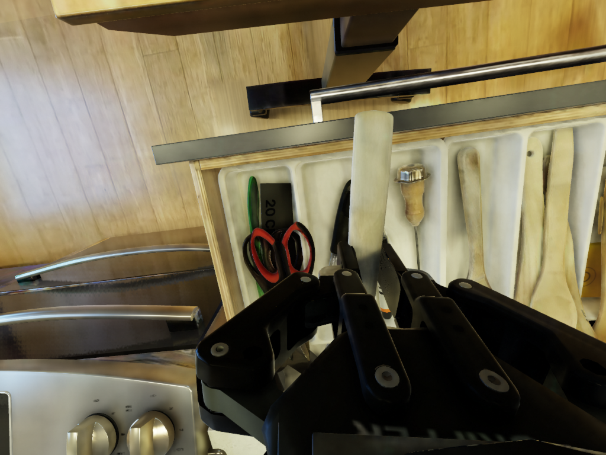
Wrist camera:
- the spot at <237, 66> depth from viewpoint: 103.5 cm
- the oven door at pixel <95, 265> z-depth: 84.4 cm
- the spot at <497, 239> z distance from camera: 39.6 cm
- distance from camera to the drawer at pixel <206, 172>: 33.1 cm
